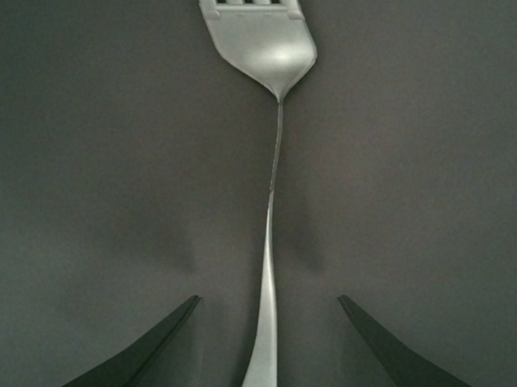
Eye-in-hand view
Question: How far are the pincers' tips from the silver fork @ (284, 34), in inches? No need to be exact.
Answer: Roughly 3 inches.

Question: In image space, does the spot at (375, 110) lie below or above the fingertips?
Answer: Above.

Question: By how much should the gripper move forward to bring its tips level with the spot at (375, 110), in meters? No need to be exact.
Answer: Roughly 0.03 meters.

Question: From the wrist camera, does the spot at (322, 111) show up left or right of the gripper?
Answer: Right.

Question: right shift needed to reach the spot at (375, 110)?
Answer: Yes.

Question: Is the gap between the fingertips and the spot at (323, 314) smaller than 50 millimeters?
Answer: Yes.

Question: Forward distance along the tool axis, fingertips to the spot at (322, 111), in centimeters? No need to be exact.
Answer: Roughly 3 centimeters.

